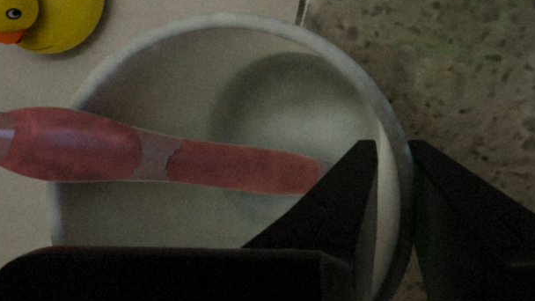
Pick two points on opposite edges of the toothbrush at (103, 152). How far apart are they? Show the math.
True size ≈ 1.3 cm
Edges: (101, 181), (107, 118)
Apparent size = √((107 − 101)² + (181 − 118)²) = 63 px
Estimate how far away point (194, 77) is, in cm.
13.2
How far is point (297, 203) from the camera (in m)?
0.072
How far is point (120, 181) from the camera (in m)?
0.114
